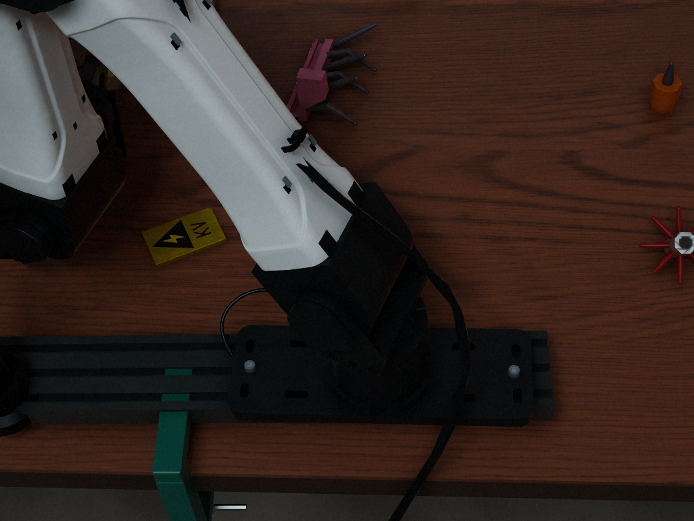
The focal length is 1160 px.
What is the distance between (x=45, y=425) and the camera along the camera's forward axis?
2.675 ft

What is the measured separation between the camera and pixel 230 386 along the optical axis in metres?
0.787

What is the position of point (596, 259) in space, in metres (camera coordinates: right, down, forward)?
(0.188, -0.001, 0.879)

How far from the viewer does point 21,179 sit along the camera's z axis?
0.716 metres

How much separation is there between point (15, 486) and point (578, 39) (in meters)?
0.600

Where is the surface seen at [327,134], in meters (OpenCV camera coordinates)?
(-0.017, -0.105, 0.971)

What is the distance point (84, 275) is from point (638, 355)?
1.373 ft

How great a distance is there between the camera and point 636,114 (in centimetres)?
96.7

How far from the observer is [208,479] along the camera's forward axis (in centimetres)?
79.3

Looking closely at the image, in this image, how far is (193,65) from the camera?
1.919 feet

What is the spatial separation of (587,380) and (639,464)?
2.80 inches

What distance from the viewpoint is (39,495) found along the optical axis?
5.251 ft

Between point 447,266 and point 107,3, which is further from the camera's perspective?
point 447,266

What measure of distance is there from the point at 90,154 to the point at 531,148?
1.249 ft

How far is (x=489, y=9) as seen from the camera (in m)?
1.055

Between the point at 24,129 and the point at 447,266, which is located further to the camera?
the point at 447,266
